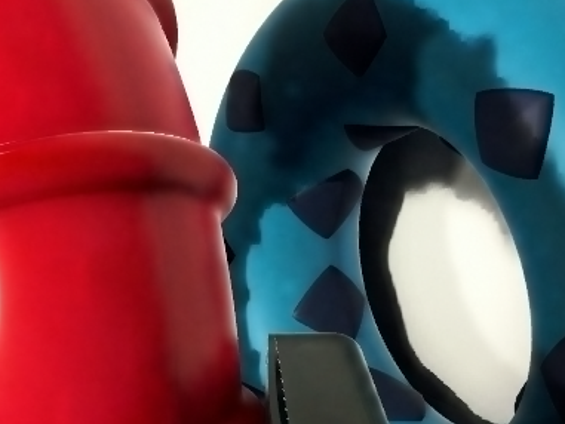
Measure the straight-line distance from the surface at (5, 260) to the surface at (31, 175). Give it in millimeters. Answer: 6 millimeters
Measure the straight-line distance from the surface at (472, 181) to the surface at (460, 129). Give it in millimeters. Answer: 39 millimeters
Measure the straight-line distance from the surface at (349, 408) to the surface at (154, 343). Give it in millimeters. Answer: 13 millimeters
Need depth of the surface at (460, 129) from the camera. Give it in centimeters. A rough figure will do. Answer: 11 centimeters
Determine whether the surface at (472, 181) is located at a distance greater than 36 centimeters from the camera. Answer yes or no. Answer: no
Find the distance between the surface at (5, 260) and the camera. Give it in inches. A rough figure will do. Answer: 2 inches
